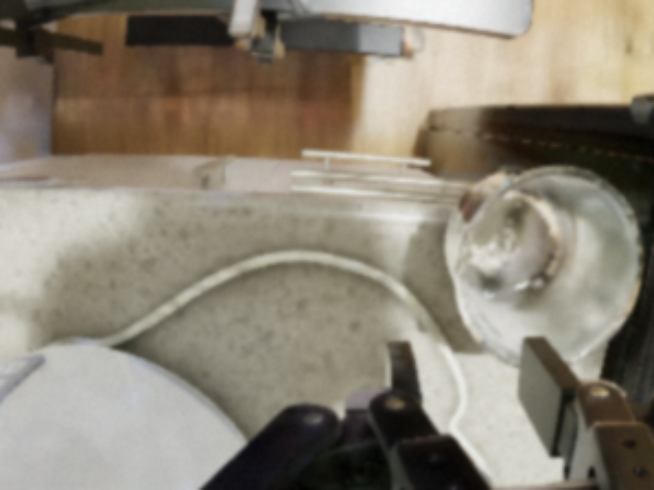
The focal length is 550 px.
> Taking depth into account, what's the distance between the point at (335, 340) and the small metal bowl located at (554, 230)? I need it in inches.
6.2 inches
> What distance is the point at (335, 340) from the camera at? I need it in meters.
0.352 meters
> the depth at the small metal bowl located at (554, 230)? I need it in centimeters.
33.4 centimeters
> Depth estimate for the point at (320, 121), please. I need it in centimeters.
121.1 centimeters
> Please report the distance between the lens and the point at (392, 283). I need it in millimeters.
337 millimeters
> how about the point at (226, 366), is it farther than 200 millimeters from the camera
yes
